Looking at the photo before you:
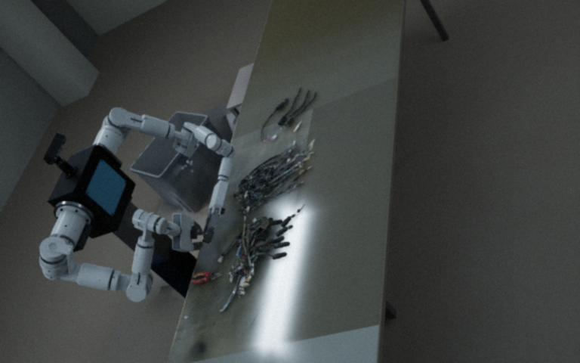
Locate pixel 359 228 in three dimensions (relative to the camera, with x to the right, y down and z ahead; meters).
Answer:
(0.278, 0.188, 2.847)

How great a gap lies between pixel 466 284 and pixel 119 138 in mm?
1793

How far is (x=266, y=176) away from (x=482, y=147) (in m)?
1.297

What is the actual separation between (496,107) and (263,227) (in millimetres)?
1737

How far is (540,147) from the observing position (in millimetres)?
3685

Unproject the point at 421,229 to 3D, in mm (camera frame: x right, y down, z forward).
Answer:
(693, 254, 3779)

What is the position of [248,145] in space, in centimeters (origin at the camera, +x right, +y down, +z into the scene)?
(-21.5, -18.7, 372.8)

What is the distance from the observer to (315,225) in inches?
118.57

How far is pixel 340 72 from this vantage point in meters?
3.687

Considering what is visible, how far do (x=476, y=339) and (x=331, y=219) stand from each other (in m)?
0.864

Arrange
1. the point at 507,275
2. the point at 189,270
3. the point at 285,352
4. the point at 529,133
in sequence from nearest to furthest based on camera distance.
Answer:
1. the point at 285,352
2. the point at 507,275
3. the point at 189,270
4. the point at 529,133

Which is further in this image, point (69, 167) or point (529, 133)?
point (529, 133)

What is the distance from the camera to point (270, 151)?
357.4cm

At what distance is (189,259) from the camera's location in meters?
3.580

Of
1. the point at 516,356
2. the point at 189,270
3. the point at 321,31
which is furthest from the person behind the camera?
the point at 321,31

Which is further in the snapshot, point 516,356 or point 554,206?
point 554,206

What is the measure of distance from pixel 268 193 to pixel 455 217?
1.028 meters

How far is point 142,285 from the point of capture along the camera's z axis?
2.942 m

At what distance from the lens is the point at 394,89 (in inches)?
131.09

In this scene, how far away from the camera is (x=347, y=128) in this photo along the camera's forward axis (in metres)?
3.338

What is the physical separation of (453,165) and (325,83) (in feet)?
2.862

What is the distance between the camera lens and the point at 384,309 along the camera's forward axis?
8.304 feet

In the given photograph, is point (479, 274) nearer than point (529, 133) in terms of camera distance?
Yes
